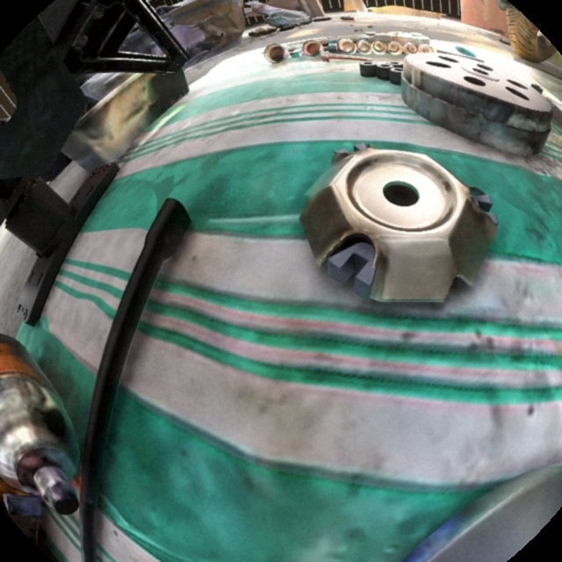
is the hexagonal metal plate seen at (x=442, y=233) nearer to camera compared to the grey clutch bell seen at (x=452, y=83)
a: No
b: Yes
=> b: Yes
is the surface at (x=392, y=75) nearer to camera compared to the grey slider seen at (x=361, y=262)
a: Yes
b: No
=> b: No
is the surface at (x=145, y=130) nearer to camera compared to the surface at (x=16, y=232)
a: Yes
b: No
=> b: No
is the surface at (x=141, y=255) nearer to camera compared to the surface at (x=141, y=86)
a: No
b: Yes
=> b: Yes
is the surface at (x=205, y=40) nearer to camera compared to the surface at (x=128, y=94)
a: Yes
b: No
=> b: No
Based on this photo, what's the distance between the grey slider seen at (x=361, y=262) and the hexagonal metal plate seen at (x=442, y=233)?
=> 3.1cm
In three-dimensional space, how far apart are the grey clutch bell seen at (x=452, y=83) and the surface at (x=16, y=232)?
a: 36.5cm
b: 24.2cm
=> a: 36.5cm
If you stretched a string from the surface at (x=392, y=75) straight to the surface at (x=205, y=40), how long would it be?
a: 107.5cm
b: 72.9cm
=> b: 72.9cm
